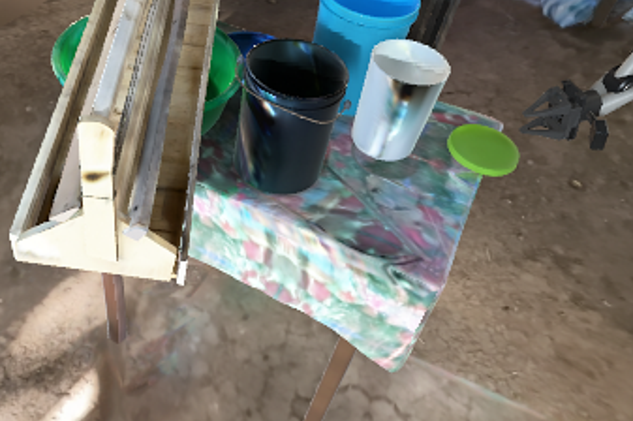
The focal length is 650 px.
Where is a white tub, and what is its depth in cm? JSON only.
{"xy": [401, 96], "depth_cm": 107.4}
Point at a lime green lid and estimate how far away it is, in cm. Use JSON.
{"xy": [472, 151], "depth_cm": 122.3}
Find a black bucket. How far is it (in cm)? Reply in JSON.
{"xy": [288, 138], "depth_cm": 101.0}
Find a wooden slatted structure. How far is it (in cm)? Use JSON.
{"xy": [108, 134], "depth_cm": 64.0}
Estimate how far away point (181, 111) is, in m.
1.03
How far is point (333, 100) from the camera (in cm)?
98.1
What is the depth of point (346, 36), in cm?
114.1
